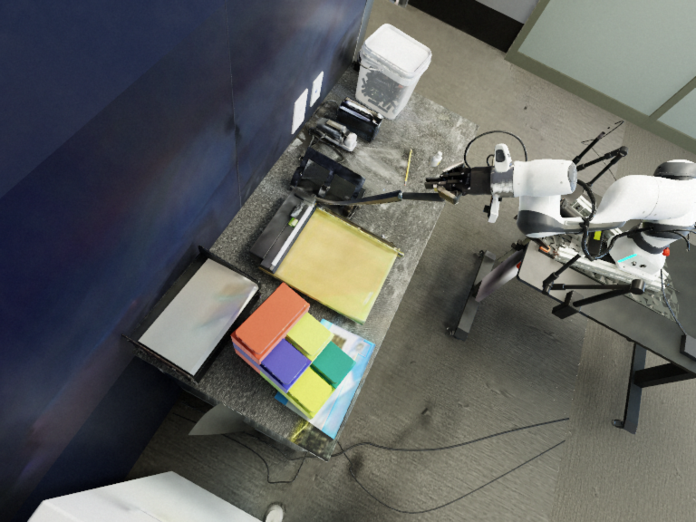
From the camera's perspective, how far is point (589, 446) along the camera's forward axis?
2.19 meters

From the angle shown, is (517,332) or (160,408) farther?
(517,332)

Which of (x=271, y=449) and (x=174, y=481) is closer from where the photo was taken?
(x=174, y=481)

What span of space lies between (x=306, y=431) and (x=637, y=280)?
1.10 meters

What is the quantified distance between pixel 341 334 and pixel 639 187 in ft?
2.91

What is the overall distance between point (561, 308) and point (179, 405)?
1684 mm

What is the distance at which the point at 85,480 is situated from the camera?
1.31 meters

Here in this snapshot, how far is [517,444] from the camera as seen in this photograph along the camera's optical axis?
2117 millimetres

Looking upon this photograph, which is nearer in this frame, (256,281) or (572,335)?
(256,281)

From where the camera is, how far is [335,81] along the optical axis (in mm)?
1707

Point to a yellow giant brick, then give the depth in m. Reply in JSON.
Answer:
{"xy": [314, 386], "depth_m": 1.115}

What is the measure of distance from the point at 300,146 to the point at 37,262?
3.476 feet

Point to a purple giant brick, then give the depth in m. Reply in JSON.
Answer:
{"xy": [277, 366], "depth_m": 1.055}

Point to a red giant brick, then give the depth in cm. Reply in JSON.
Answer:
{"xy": [276, 309], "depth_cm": 105.0}

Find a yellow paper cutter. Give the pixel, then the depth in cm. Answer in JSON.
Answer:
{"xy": [333, 242], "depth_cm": 135.4}

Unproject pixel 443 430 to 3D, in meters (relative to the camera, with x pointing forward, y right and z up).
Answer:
(2.073, 0.484, -0.856)

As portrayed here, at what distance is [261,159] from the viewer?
53.11 inches

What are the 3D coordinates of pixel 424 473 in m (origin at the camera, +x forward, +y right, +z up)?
(1.970, 0.369, -1.023)

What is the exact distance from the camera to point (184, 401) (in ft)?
6.18

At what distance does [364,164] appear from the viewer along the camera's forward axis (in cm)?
158.0

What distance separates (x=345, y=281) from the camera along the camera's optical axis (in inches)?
51.31
